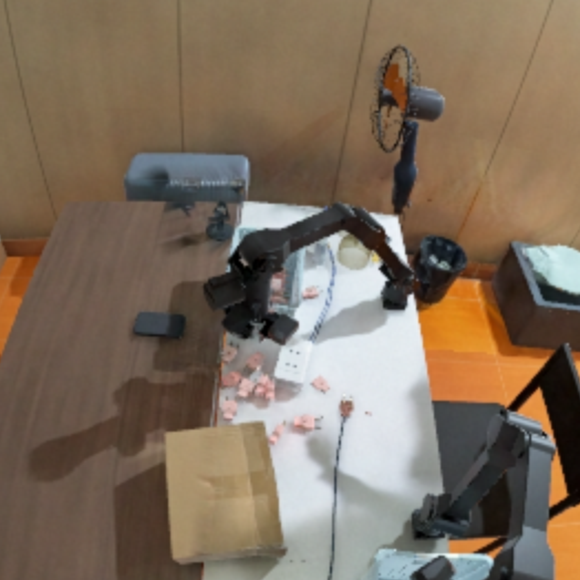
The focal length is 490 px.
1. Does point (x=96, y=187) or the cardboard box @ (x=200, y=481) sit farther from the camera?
point (x=96, y=187)
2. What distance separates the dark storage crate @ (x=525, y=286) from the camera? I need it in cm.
209 centimetres
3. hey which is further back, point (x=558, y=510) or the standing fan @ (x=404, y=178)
the standing fan @ (x=404, y=178)
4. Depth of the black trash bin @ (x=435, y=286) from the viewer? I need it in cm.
221 centimetres
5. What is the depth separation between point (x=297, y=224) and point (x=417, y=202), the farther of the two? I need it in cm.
125 centimetres
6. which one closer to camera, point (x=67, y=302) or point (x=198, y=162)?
point (x=67, y=302)
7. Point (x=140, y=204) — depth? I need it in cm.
155 centimetres
